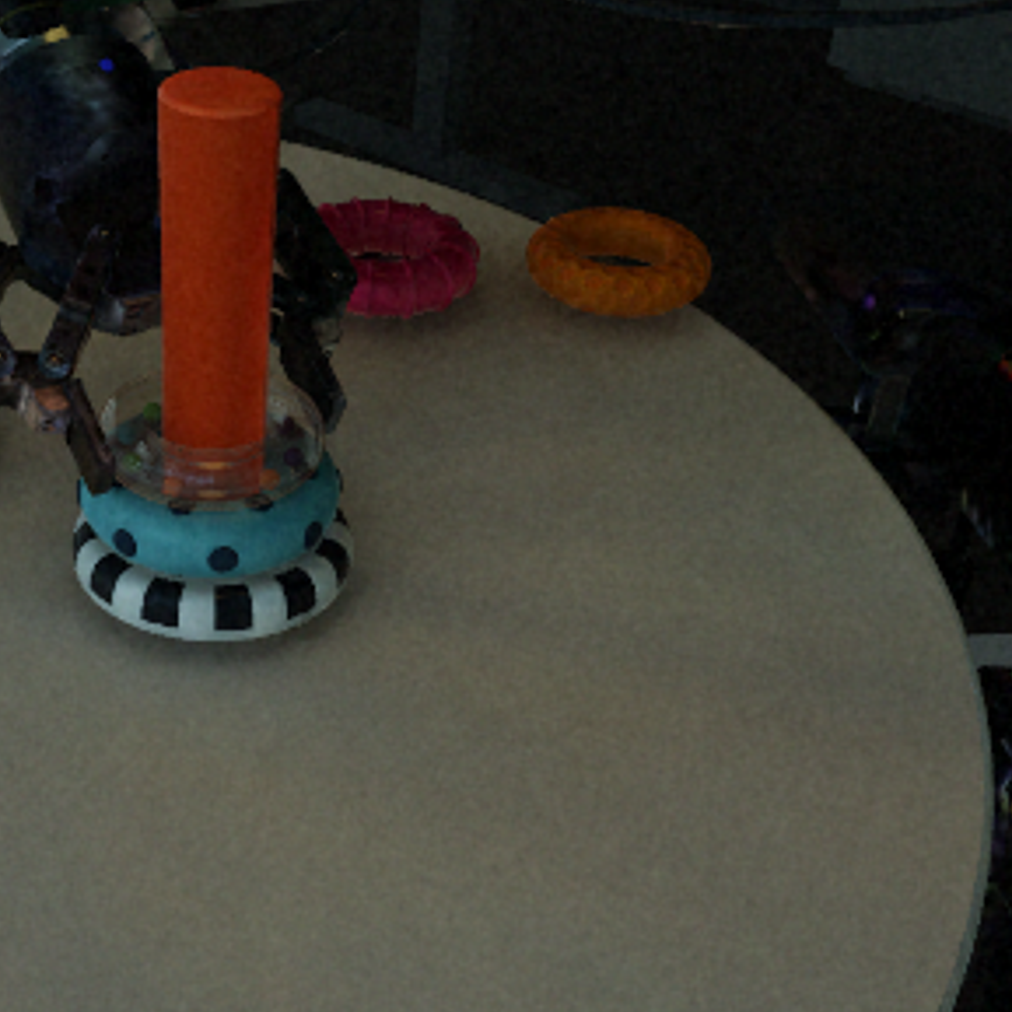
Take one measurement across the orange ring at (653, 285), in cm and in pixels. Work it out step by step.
True size ~ 8.8 cm
Edges: (525, 262), (710, 262)
Size in pixels = 710 - 525 = 185 px
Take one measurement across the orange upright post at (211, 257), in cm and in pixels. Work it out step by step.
True size ~ 3.7 cm
Edges: (161, 257), (272, 257)
Size in pixels = 272 - 161 = 111 px
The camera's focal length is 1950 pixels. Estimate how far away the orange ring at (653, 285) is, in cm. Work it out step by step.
Depth = focal length * true size / size in pixels = 1950 * 8.8 / 185 = 92.8 cm
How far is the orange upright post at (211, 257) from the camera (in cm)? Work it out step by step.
Depth = focal length * true size / size in pixels = 1950 * 3.7 / 111 = 65.0 cm
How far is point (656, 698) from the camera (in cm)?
69.4
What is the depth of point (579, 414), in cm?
85.2
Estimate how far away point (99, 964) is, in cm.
58.5
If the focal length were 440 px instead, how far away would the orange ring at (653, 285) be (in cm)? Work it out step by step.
Depth = focal length * true size / size in pixels = 440 * 8.8 / 185 = 20.9 cm
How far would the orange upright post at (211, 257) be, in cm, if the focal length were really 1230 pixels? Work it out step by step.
Depth = focal length * true size / size in pixels = 1230 * 3.7 / 111 = 41.0 cm
